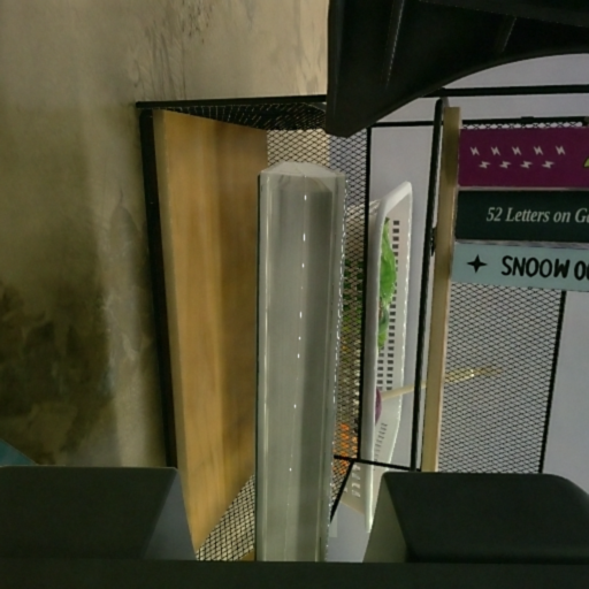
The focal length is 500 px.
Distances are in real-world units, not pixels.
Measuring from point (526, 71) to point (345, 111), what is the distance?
1.534 ft

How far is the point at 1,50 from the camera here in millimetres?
191

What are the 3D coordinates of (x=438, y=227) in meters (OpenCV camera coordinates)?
(0.070, -0.033, 0.243)

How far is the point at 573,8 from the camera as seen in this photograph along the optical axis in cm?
15.8

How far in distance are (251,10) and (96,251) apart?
25.9 centimetres

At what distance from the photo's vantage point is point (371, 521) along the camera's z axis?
1.667 ft

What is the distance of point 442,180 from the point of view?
237 mm

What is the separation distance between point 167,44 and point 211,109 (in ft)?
0.187

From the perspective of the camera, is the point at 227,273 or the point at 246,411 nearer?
the point at 227,273

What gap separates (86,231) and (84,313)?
0.040 m

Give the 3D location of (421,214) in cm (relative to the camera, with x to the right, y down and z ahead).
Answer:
(16.9, -10.6, 66.7)

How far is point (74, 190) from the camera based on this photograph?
0.232 metres

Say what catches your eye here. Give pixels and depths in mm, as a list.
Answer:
- wooden shelf (213, 217): 332 mm
- purple book (564, 154): 217 mm

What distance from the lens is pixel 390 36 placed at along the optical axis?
18.4cm

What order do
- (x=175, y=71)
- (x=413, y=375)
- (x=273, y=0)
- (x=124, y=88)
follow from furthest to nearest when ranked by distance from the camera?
(x=413, y=375) > (x=273, y=0) > (x=175, y=71) > (x=124, y=88)

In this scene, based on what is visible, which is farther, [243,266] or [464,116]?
[464,116]

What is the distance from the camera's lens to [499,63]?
0.180m

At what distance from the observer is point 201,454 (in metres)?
0.340
